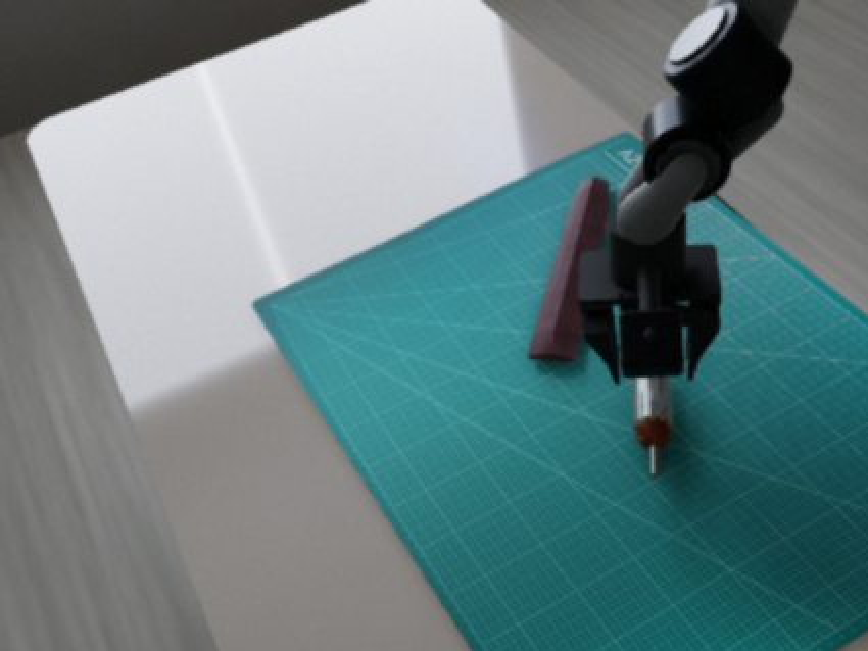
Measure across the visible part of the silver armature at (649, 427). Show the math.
Physical size ~ 3.1 cm
Edges: (633, 427), (671, 427)
Apparent size = 671 - 633 = 38 px
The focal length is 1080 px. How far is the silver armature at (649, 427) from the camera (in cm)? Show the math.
Depth = focal length * physical size / apparent size = 1080 * 3.1 / 38 = 88.1 cm
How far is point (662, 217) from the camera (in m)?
0.723
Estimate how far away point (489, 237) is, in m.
1.086
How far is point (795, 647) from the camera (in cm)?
73.9
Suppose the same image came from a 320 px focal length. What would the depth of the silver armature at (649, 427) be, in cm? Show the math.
Depth = focal length * physical size / apparent size = 320 * 3.1 / 38 = 26.1 cm
